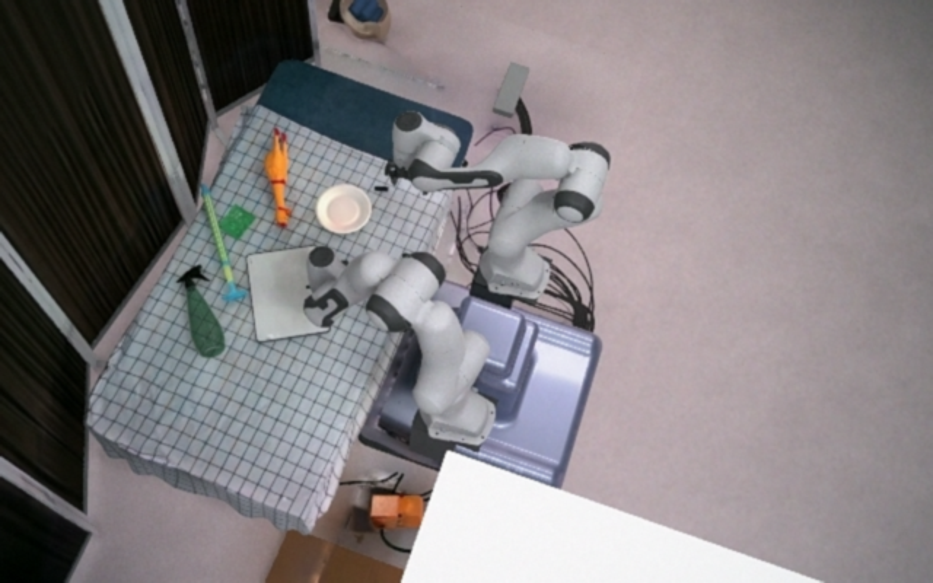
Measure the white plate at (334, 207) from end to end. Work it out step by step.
True size: about 17.2 cm
Endpoints: (325, 190), (361, 227)
Size in pixels = sqrt((361 - 325)^2 + (227 - 190)^2) = 52 px
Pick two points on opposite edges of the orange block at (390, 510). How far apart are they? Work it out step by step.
True size: about 18.1 cm
Endpoints: (370, 510), (422, 510)
Size in pixels = 422 - 370 = 52 px
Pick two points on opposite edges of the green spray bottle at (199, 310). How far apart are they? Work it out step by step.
True size: about 23.6 cm
Endpoints: (191, 285), (214, 357)
Size in pixels = sqrt((214 - 191)^2 + (357 - 285)^2) = 76 px
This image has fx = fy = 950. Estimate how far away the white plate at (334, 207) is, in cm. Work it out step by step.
Depth = focal length * true size / size in pixels = 950 * 17.2 / 52 = 314.2 cm
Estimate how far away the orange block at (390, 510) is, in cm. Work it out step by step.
Depth = focal length * true size / size in pixels = 950 * 18.1 / 52 = 330.7 cm
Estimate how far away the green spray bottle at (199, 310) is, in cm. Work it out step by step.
Depth = focal length * true size / size in pixels = 950 * 23.6 / 76 = 295.0 cm
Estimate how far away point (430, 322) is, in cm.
224.0
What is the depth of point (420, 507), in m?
3.346
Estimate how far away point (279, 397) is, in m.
2.782
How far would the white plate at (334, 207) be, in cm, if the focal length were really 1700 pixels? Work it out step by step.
Depth = focal length * true size / size in pixels = 1700 * 17.2 / 52 = 562.3 cm
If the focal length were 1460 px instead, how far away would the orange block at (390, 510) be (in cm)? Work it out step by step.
Depth = focal length * true size / size in pixels = 1460 * 18.1 / 52 = 508.2 cm
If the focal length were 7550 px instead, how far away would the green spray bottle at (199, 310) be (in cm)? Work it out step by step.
Depth = focal length * true size / size in pixels = 7550 * 23.6 / 76 = 2344.5 cm
